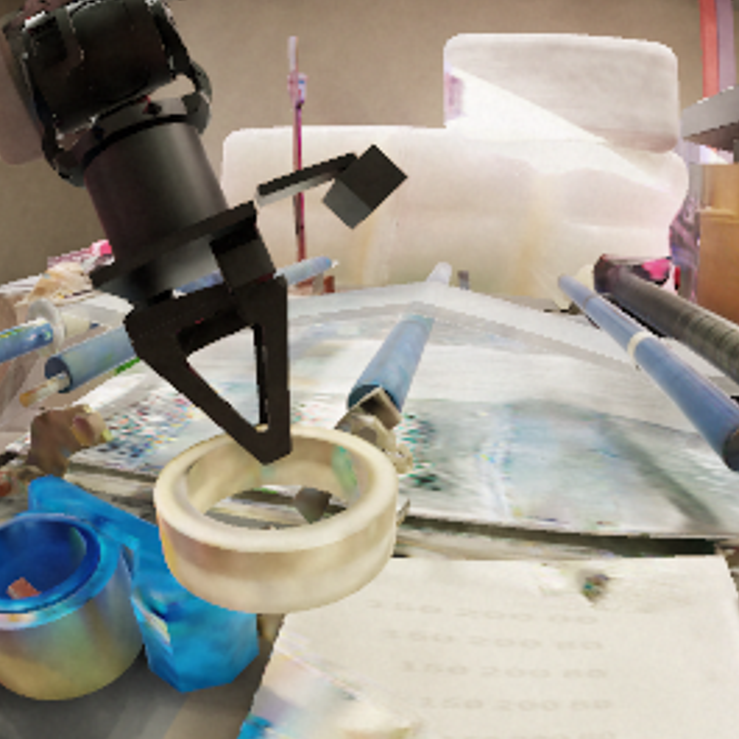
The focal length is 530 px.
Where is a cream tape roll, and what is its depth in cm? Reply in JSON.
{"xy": [202, 475], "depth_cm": 21.8}
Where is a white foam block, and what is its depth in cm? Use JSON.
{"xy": [567, 87], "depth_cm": 111.1}
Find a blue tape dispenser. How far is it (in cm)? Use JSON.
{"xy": [73, 609], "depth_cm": 20.5}
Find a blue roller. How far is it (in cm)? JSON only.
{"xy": [112, 349], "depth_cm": 44.6}
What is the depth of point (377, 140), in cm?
140.9
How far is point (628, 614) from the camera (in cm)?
25.9
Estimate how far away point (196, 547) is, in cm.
16.6
